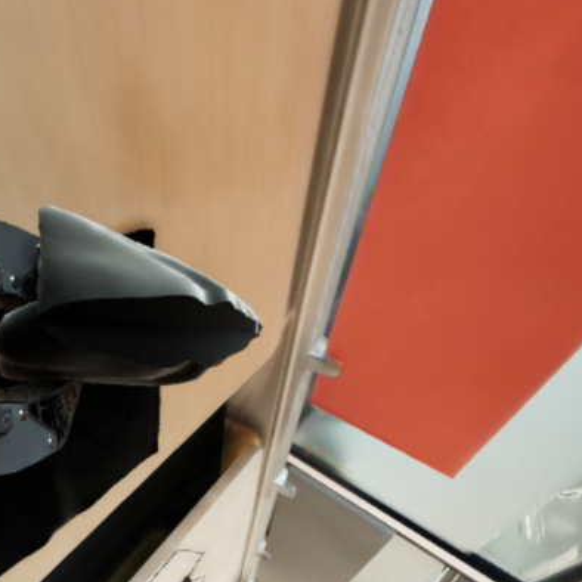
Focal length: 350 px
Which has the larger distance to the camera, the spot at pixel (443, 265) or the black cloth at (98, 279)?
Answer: The spot at pixel (443, 265)
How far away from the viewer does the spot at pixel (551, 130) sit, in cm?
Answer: About 51.1 cm
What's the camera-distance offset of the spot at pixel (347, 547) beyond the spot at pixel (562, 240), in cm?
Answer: About 46.5 cm
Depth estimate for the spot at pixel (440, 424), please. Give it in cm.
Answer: About 69.4 cm
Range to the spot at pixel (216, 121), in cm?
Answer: About 35.7 cm
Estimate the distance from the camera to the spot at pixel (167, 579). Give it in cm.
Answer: About 61.4 cm
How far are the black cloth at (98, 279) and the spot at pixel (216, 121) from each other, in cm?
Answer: About 27.9 cm
